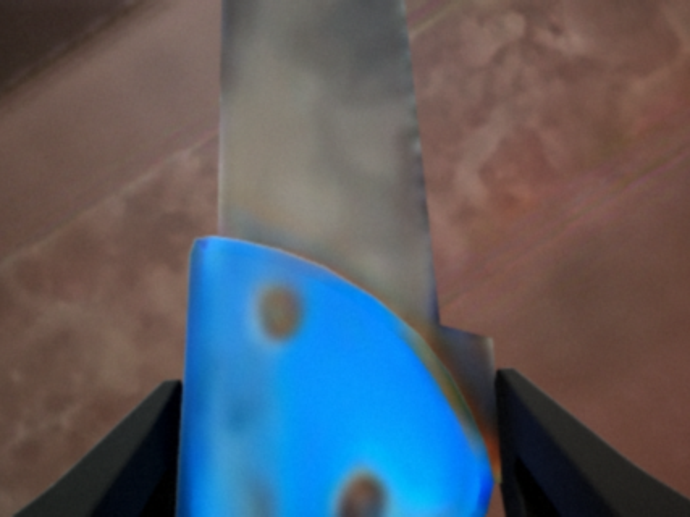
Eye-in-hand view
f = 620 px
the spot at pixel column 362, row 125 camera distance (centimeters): 11
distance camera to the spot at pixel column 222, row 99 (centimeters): 11
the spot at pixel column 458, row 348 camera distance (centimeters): 11
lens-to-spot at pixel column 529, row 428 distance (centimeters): 9
